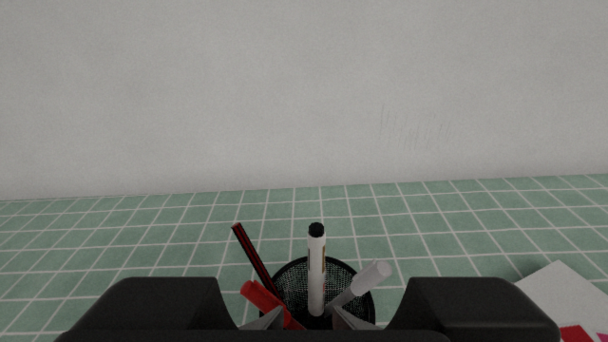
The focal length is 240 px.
### Which is closest to the camera between point (193,28) and the long dark red rod at (268,282)? Use a full sentence.
Weighing point (193,28) against the long dark red rod at (268,282) for camera distance, the nearer is the long dark red rod at (268,282).

### In three-dimensional space, how far apart are point (427,241) and the grey capped pen at (343,295), in centimetres? Use a full sentence.
The distance separating point (427,241) and the grey capped pen at (343,295) is roughly 19.2 cm.

### Camera-to-white marker at (316,228) range, in centimetres? Use a full sentence.
The photo places the white marker at (316,228) at a depth of 19.1 cm.

